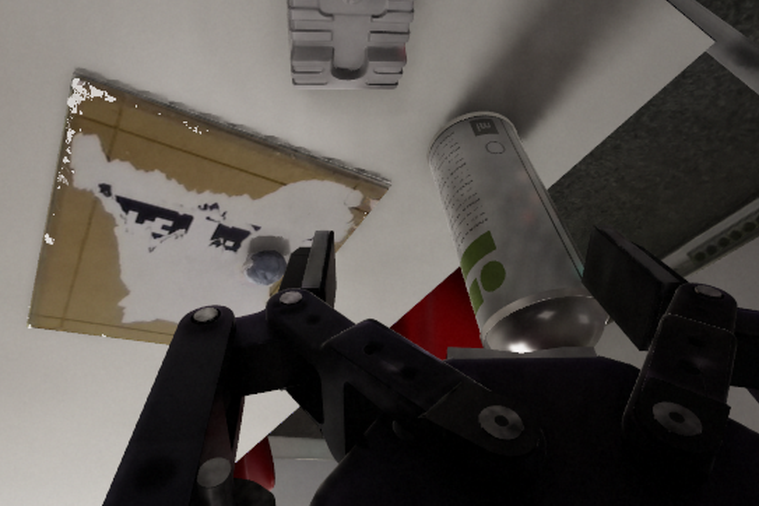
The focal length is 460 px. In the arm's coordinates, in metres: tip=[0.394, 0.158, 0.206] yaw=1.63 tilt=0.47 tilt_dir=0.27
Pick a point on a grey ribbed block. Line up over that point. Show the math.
Grey ribbed block: at (340, 6)
Spot straight below the gripper: (395, 47)
Error right in the image ≈ -0.033 m
Error up in the image ≈ 0.047 m
Image right, in the arm's axes = (cos(yaw), sin(yaw)) = (cos(1.63), sin(1.63)) = (-0.059, 0.998)
Image up, in the arm's axes = (-sin(yaw), cos(yaw)) = (-0.998, -0.059)
Move = error right * image right + error up * image up = -0.033 * (-0.059, 0.998) + 0.047 * (-0.998, -0.059) = (-0.045, -0.036) m
Target = tip + move = (0.394, 0.158) + (-0.045, -0.036) = (0.349, 0.122) m
Distance to move = sqrt((-0.045)^2 + (-0.036)^2) = 0.058 m
Lined up to begin with (within 0.02 m)? 0.058 >= 0.02, so no
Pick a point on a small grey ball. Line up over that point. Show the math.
Small grey ball: at (269, 270)
Spot straight below the gripper: (395, 47)
Error right in the image ≈ -0.099 m
Error up in the image ≈ -0.172 m
Image right, in the arm's axes = (cos(yaw), sin(yaw)) = (cos(1.63), sin(1.63)) = (-0.059, 0.998)
Image up, in the arm's axes = (-sin(yaw), cos(yaw)) = (-0.998, -0.059)
Move = error right * image right + error up * image up = -0.099 * (-0.059, 0.998) + (-0.172) * (-0.998, -0.059) = (0.177, -0.089) m
Target = tip + move = (0.394, 0.158) + (0.177, -0.089) = (0.571, 0.069) m
Distance to move = sqrt(0.177^2 + (-0.089)^2) = 0.198 m
Lined up to begin with (within 0.02 m)? 0.198 >= 0.02, so no
